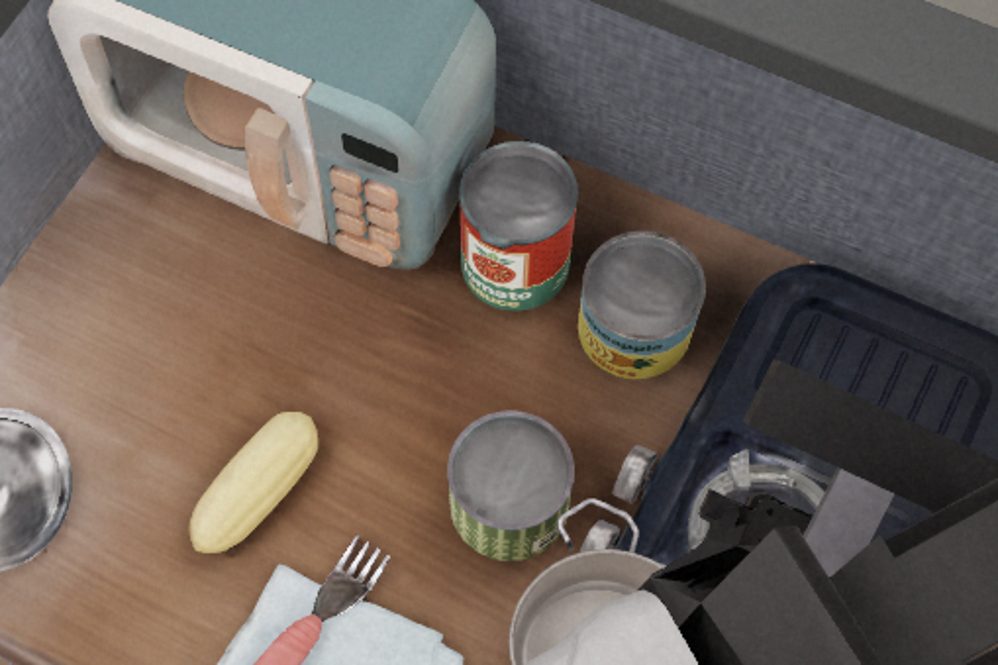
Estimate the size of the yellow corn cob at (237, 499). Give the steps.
True size ~ 9.3 cm
Endpoints: (194, 548), (311, 419)
Apparent size = sqrt((311 - 194)**2 + (548 - 419)**2) = 174 px
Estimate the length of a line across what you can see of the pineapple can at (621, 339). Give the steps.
True size ~ 5.9 cm
Endpoints: (578, 330), (685, 352)
Apparent size = sqrt((685 - 578)**2 + (352 - 330)**2) = 109 px
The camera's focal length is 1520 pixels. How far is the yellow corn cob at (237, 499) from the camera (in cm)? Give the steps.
Distance from the camera = focal length * true size / apparent size = 1520 * 9.3 / 174 = 81.2 cm
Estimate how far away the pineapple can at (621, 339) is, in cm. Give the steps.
Distance from the camera = focal length * true size / apparent size = 1520 * 5.9 / 109 = 82.3 cm
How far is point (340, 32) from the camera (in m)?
0.752
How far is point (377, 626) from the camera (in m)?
0.788
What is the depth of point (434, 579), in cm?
80.2
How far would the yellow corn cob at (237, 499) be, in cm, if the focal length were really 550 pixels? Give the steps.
Distance from the camera = focal length * true size / apparent size = 550 * 9.3 / 174 = 29.4 cm
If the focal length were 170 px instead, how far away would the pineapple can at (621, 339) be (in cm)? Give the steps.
Distance from the camera = focal length * true size / apparent size = 170 * 5.9 / 109 = 9.2 cm
